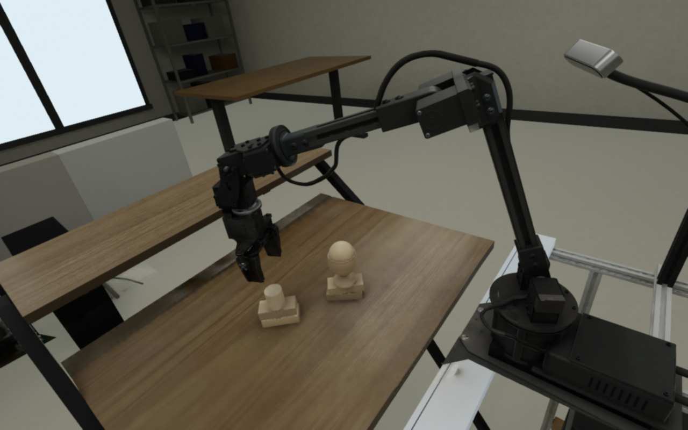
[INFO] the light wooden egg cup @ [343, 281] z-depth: 59.4 cm
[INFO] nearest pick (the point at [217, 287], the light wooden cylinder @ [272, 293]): the light wooden cylinder @ [272, 293]
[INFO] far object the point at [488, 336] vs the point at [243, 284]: the point at [243, 284]
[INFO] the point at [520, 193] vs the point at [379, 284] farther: the point at [379, 284]
